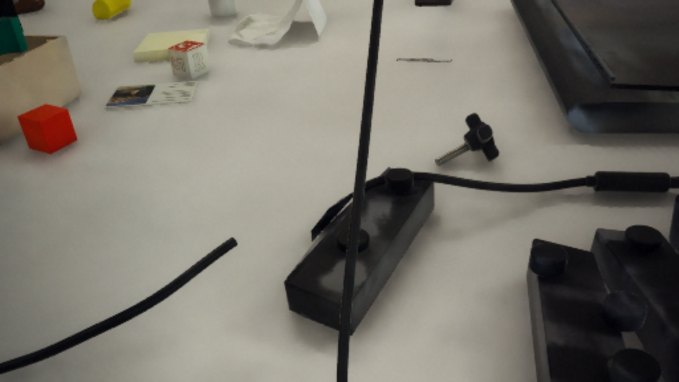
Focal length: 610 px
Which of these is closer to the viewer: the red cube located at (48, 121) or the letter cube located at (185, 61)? red cube
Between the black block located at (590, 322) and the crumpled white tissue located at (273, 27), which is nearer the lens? black block
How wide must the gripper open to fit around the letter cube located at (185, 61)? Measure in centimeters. 4.0
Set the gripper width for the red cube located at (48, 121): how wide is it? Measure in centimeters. 4.0
